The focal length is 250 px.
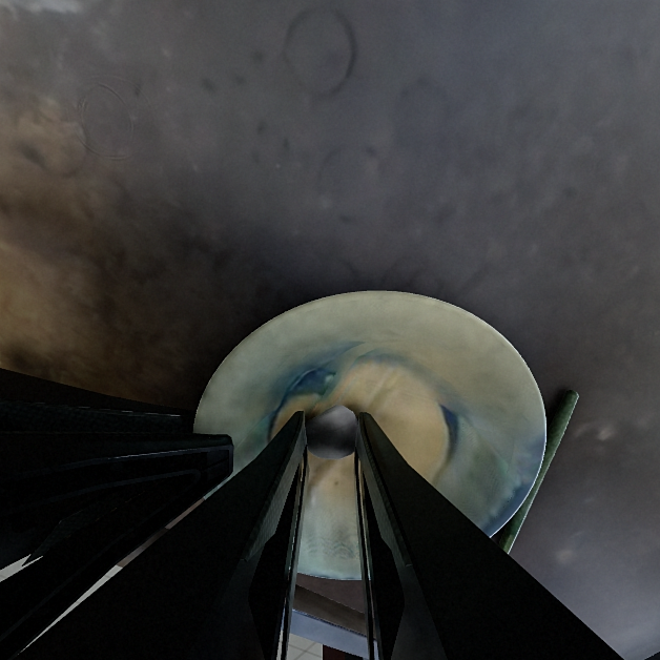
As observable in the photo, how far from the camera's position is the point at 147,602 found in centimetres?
3.1

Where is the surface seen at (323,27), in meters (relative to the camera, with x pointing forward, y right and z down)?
(0.071, -0.002, -0.085)

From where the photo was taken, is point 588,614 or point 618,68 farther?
point 588,614

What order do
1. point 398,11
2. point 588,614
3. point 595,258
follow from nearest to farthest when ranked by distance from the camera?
1. point 398,11
2. point 595,258
3. point 588,614

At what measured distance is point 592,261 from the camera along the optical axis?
0.090 metres

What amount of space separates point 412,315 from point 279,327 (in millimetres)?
38

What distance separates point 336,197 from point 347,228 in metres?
0.010

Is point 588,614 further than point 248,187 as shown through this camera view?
Yes

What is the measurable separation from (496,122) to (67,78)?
0.420ft

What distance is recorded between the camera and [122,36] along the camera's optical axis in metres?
0.071

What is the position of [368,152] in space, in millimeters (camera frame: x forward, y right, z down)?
(80, 12, -56)

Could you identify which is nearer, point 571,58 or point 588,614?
point 571,58

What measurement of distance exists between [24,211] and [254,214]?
0.076 m

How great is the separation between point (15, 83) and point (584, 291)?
197mm

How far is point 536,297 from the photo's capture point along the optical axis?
0.309ft

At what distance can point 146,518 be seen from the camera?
0.232ft

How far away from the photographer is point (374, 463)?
0.062m

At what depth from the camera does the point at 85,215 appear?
0.084 meters

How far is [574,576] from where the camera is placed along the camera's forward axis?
142 mm

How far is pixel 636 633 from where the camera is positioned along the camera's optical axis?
0.524 feet

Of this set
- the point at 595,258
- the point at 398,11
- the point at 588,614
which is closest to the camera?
the point at 398,11

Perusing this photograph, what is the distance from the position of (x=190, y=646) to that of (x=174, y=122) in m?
0.114

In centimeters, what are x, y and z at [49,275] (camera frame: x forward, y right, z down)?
(9.0, -10.0, -1.9)
